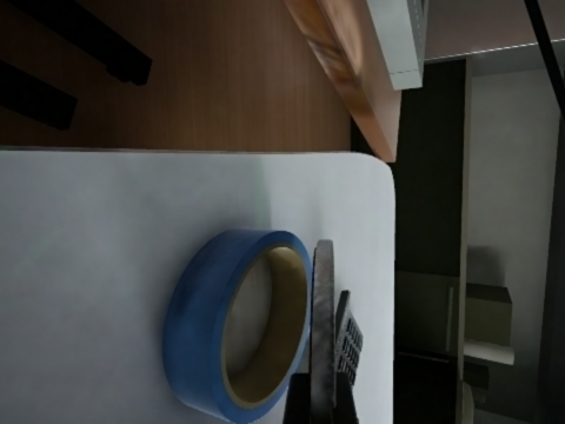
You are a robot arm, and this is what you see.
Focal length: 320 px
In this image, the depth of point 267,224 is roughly 21.0 cm.
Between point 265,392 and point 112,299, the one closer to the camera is point 112,299.
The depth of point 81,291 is 11.5 cm.
